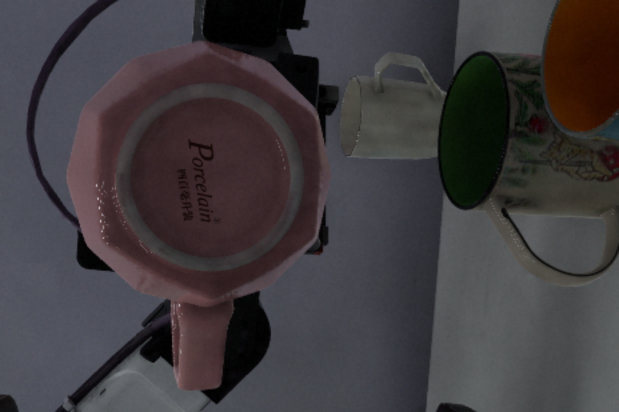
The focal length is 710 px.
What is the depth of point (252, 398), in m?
0.84
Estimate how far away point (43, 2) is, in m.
0.76
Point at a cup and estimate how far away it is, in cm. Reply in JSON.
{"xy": [535, 170], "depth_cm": 42.1}
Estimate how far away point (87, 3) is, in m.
0.77
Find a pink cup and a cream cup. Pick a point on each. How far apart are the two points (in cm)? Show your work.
Pink cup: at (156, 167), depth ≈ 17.9 cm
Cream cup: at (390, 110), depth ≈ 70.0 cm
Offset in the image plane ≈ 18.1 cm
Depth offset = 70.0 - 17.9 = 52.1 cm
Straight-line distance = √(offset in the image plane² + depth offset²) = √(18.1² + 52.1²) = 55.2 cm
